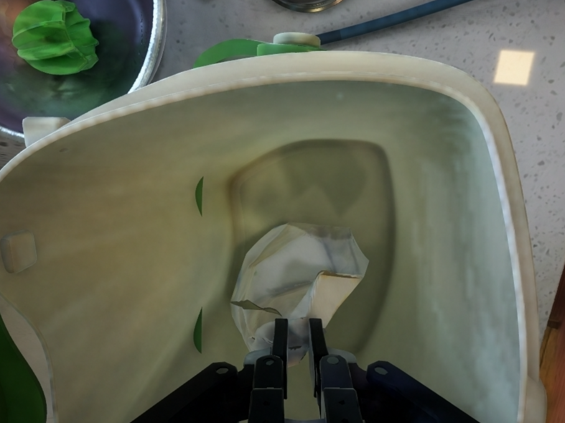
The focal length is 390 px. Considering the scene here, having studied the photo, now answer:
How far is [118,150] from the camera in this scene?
6.10 inches

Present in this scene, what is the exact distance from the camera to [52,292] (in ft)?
0.49

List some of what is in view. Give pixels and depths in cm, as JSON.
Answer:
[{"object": "white paper towel", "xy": [277, 272], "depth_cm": 26.7}, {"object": "green lemon reamer", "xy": [59, 48], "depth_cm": 30.0}]

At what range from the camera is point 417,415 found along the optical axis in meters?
0.14

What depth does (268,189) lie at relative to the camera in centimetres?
34.4

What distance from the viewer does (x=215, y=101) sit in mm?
127

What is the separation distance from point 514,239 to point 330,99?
80mm

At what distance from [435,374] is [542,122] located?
216mm

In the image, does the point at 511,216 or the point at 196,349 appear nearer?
the point at 511,216

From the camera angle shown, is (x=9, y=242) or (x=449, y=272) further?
(x=449, y=272)

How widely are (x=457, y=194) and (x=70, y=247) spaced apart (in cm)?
16.5

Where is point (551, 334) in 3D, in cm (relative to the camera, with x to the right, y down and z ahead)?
(87.3, 39.9, 124.1)

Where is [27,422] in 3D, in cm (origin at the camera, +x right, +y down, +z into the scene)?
(-9.7, 8.0, 14.8)

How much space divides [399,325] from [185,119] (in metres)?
0.23

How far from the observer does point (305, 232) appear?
0.29m

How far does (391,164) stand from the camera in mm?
306

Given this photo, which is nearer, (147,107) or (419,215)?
(147,107)

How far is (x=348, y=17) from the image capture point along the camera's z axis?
30.7 cm
